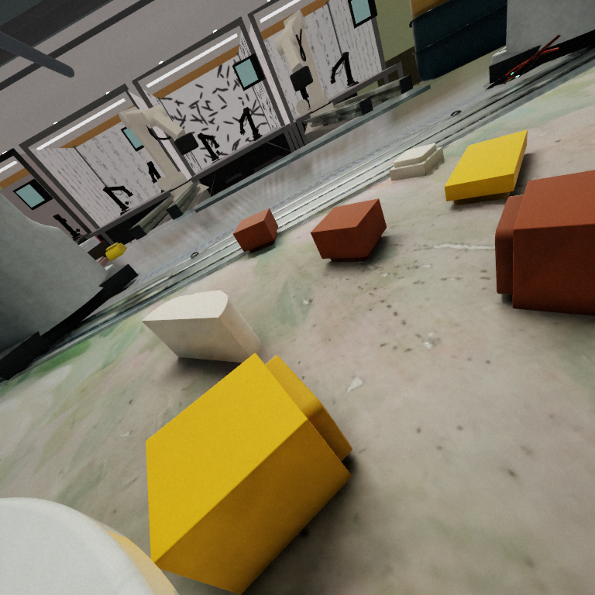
(1) Farther one, the yellow toy brick located at (275,474) or the reddish brown toy brick located at (250,231)? Answer in a sentence.
Solution: Of the yellow toy brick located at (275,474) and the reddish brown toy brick located at (250,231), the one with the larger depth is the reddish brown toy brick.
(2) Farther one, the white toy brick located at (215,322) or pixel (475,438)? Answer in a sentence.
Solution: Of the white toy brick located at (215,322) and pixel (475,438), the one with the larger depth is the white toy brick located at (215,322).
(3) Farther one, pixel (527,97) or the dark blue tub located at (447,51)? Answer in a sentence.
Solution: Of pixel (527,97) and the dark blue tub located at (447,51), the one with the larger depth is the dark blue tub located at (447,51).
(4) Farther one, pixel (236,526) or pixel (53,291)? Answer in a sentence.
Solution: Of pixel (236,526) and pixel (53,291), the one with the larger depth is pixel (53,291).
(5) Farther one, pixel (447,311) or pixel (397,529)? Answer in a sentence.
Solution: Of pixel (447,311) and pixel (397,529), the one with the larger depth is pixel (447,311).
